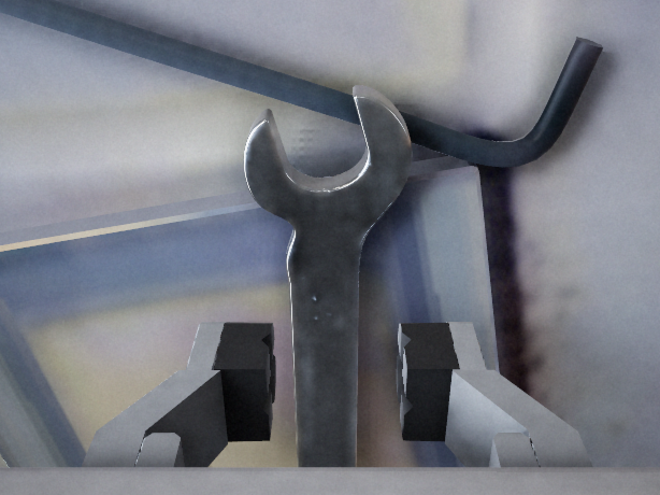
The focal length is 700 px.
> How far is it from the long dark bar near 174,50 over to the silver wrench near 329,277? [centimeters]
5.8 centimetres.
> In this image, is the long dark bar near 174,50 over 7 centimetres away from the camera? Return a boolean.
True
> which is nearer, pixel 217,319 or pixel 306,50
Pixel 306,50.
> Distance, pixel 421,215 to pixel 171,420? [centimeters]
7.1 centimetres.
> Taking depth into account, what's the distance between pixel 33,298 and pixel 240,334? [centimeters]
6.3 centimetres.
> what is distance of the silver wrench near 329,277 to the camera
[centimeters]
15.6 centimetres.
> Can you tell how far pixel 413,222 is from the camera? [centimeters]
15.7 centimetres.
